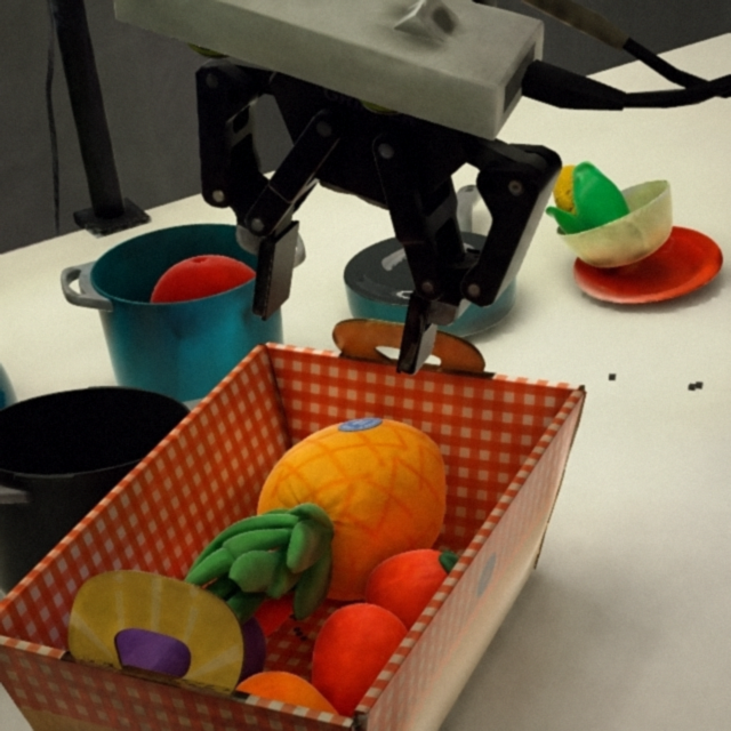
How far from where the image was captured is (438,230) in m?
0.68

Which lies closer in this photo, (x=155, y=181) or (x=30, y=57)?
(x=30, y=57)

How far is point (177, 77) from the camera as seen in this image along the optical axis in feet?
6.17

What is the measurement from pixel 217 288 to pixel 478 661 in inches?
12.49

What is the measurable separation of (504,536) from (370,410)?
15.0 centimetres

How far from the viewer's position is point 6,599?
743mm

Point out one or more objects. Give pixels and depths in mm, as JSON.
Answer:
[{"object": "large orange fruit", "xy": [344, 517], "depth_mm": 818}, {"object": "pale bowl", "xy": [605, 246], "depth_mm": 1139}]

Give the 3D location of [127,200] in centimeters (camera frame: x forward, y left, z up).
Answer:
(136.3, 18.4, 12.8)

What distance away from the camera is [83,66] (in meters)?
1.29

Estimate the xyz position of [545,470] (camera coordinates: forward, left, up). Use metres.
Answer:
(0.816, -0.083, -0.048)

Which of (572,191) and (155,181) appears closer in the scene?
(572,191)

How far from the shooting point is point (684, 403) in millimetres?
1025

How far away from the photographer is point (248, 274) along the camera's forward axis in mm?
1068

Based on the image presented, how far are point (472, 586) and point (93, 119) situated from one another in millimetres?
666

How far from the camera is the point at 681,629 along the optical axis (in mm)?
842

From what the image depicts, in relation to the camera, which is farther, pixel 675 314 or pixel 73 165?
pixel 73 165

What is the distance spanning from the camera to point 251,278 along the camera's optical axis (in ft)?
3.50

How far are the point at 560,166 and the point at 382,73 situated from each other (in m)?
0.13
